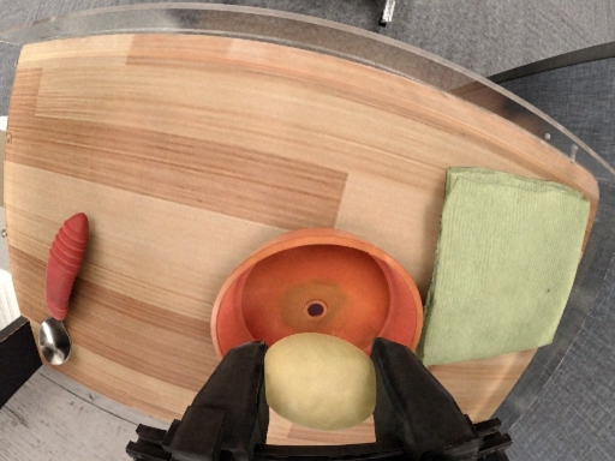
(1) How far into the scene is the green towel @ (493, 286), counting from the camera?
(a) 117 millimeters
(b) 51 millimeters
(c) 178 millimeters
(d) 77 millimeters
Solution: (a)
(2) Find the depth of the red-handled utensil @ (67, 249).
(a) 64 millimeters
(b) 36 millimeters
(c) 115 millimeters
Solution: (c)
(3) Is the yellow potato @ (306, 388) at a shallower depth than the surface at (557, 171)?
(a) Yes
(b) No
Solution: (a)
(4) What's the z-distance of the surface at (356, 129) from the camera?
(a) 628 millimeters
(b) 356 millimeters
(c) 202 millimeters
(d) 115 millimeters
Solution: (d)
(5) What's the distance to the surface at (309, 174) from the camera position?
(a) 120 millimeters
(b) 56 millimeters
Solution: (a)
